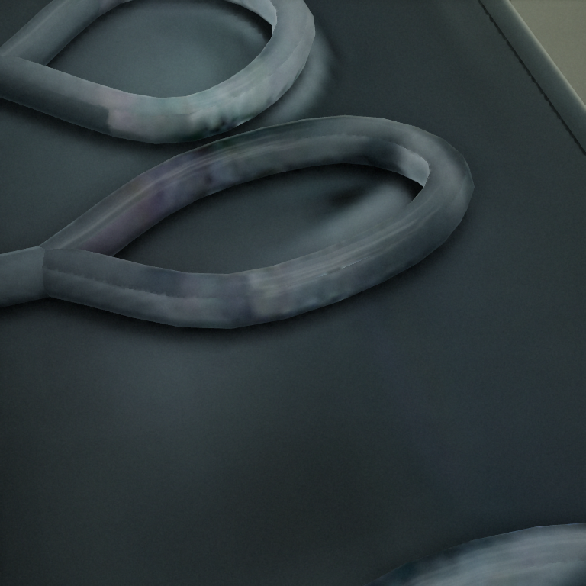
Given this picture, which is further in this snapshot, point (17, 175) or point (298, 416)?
point (17, 175)

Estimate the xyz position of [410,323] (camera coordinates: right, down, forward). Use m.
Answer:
(0.028, 0.007, 0.350)

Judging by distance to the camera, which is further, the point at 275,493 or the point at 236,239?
the point at 236,239

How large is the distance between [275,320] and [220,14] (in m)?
0.16

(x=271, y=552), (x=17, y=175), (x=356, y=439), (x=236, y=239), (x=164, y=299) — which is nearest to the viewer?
(x=271, y=552)

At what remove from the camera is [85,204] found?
0.40m

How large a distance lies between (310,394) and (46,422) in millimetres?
60

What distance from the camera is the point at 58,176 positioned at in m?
0.41

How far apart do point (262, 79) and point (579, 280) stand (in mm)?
115

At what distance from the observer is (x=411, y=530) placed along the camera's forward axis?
0.30 meters

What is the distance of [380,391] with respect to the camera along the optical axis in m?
0.33

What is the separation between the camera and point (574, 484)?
12.07 inches

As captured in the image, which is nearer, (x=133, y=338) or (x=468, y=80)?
(x=133, y=338)

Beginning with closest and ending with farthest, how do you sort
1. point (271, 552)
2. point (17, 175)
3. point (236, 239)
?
point (271, 552) → point (236, 239) → point (17, 175)

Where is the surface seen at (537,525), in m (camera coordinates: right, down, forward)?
(0.049, 0.047, 0.299)

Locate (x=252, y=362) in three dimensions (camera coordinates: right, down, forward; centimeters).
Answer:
(-0.9, 1.6, 34.5)

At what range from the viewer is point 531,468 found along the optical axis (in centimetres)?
31.1

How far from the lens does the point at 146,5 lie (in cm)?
48.3

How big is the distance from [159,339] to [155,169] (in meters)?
0.06

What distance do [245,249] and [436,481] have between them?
9.4 centimetres

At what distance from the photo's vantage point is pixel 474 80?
1.408 ft

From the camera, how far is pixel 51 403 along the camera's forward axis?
1.119 ft

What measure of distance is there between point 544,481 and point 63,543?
0.10 meters
